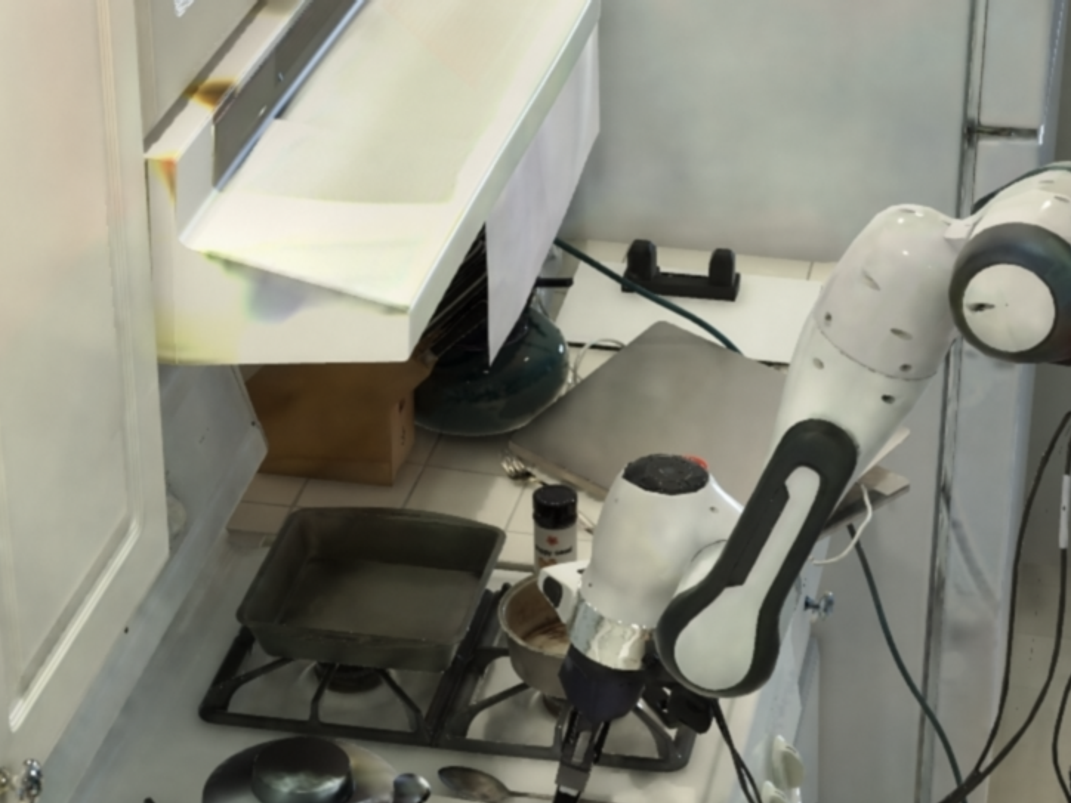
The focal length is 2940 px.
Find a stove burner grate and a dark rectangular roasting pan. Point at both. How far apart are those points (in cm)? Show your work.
Stove burner grate: at (447, 732), depth ≈ 268.0 cm
Dark rectangular roasting pan: at (323, 573), depth ≈ 288.3 cm
Gap in the image plane ≈ 19.6 cm
Depth gap = 288.3 - 268.0 = 20.3 cm
Distance = √(gap in the image plane² + depth gap²) = √(19.6² + 20.3²) = 28.2 cm
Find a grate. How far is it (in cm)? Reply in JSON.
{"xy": [243, 644], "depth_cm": 281.8}
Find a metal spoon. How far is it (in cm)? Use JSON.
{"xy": [487, 791], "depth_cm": 261.6}
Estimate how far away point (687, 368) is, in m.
3.161
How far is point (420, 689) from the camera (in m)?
2.815
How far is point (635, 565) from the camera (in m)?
2.408
